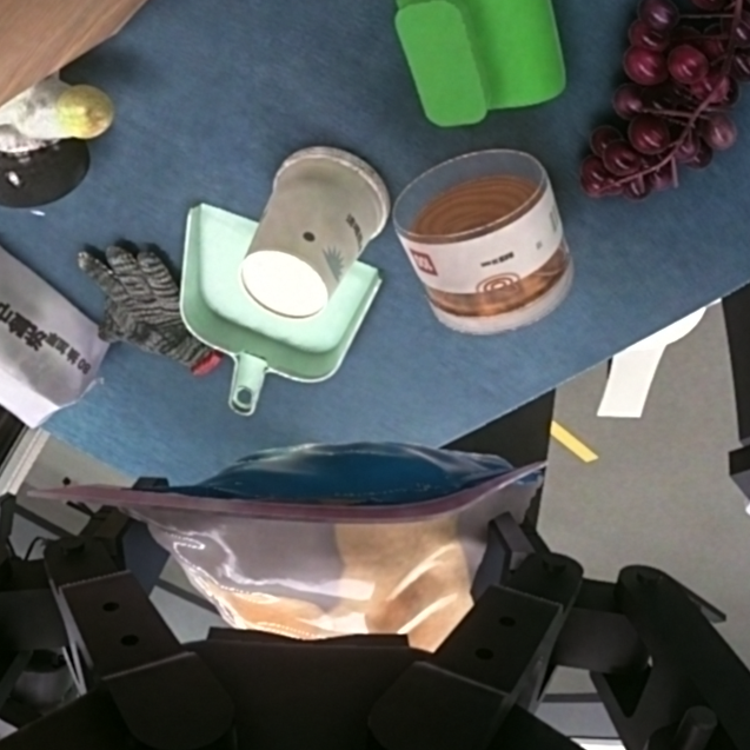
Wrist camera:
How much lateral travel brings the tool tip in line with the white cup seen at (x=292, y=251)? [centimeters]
1.5 cm left
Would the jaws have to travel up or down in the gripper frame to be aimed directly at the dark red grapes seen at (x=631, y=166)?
Up
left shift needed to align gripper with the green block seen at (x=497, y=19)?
No
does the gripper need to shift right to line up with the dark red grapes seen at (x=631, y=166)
Yes
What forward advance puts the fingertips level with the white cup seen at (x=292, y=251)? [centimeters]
15.9 cm
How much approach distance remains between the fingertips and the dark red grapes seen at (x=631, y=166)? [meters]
0.123 m
